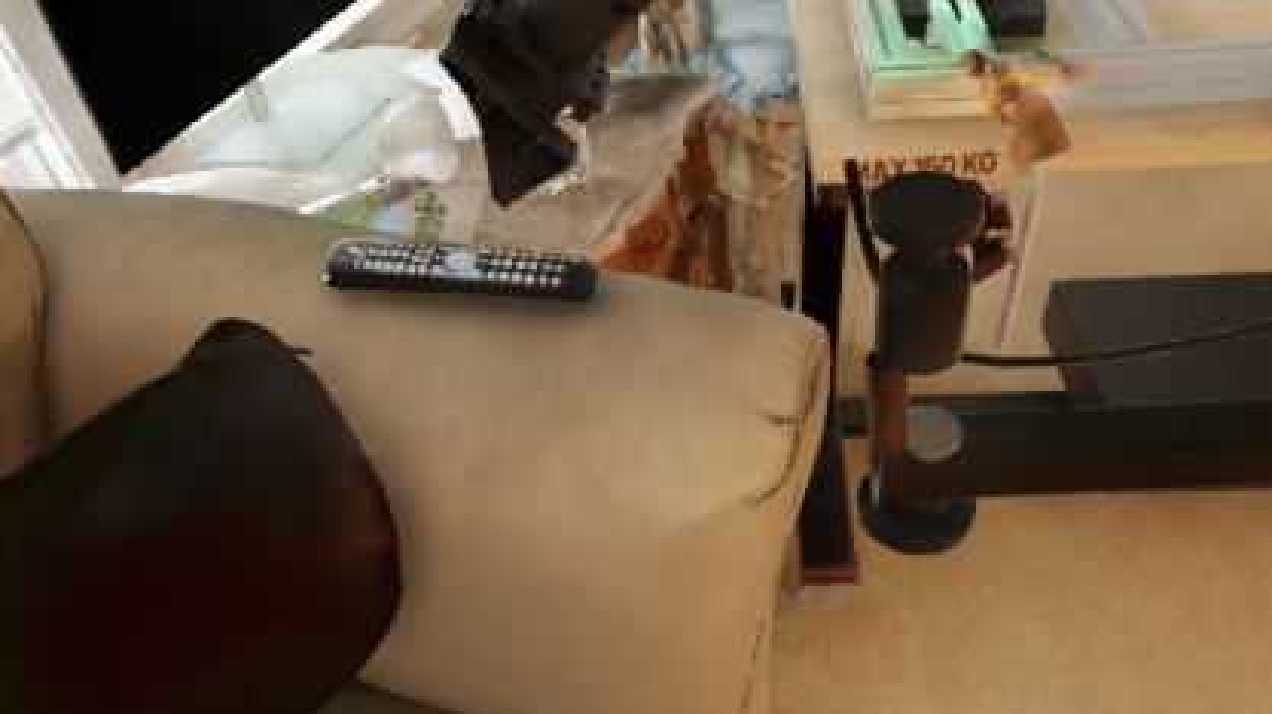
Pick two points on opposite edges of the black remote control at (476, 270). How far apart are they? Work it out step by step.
True span: about 20.7 cm
Edge pixels: (326, 262), (597, 278)
Span in the image = sqrt((597 - 326)^2 + (278 - 262)^2) = 271 px
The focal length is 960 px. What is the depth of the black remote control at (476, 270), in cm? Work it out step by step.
Distance from the camera = focal length * true span / span in the image = 960 * 20.7 / 271 = 73.3 cm
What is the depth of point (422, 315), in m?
0.730
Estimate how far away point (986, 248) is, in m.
0.868
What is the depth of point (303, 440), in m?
0.602
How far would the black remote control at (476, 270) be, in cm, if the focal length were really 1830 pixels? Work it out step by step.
Distance from the camera = focal length * true span / span in the image = 1830 * 20.7 / 271 = 139.8 cm
